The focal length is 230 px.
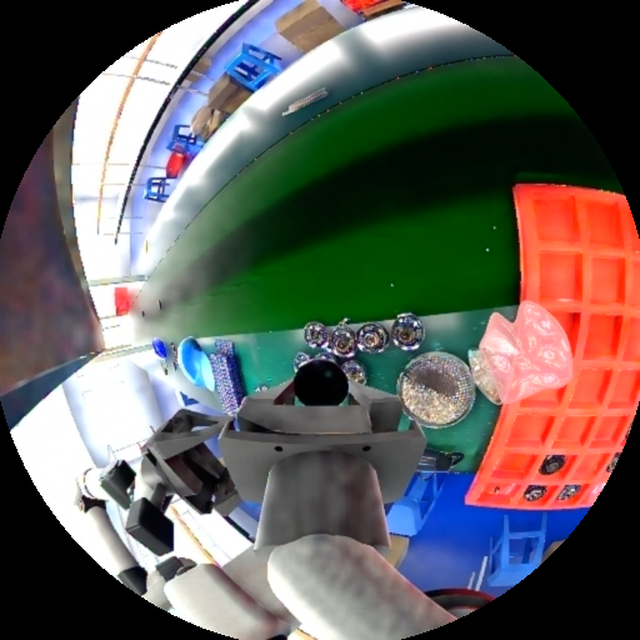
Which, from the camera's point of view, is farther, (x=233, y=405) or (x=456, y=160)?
(x=233, y=405)

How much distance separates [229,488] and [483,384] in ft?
1.11

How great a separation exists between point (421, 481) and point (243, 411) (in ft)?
3.60

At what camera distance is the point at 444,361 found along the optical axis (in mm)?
280

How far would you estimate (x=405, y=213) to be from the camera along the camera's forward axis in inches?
11.13

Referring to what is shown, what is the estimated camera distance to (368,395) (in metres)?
0.13

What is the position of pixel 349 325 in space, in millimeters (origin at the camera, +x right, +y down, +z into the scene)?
(48, 9, 370)

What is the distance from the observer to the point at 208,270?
620 mm

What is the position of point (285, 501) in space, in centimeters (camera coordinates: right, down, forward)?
(-1.3, 7.0, 6.7)

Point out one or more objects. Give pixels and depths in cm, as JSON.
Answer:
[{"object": "translucent pink plastic bag", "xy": [548, 364], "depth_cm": 14.6}, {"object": "light blue cap", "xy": [190, 349], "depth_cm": 70.9}]

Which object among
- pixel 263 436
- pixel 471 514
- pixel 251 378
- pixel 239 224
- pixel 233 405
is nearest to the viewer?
pixel 263 436

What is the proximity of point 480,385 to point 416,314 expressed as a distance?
0.14 metres

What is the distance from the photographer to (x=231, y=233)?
0.52 m

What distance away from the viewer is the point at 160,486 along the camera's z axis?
14.7 centimetres

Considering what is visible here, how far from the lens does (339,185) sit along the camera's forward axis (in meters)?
0.33

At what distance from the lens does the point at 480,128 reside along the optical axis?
18.0cm

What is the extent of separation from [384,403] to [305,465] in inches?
2.22

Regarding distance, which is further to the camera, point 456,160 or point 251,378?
point 251,378
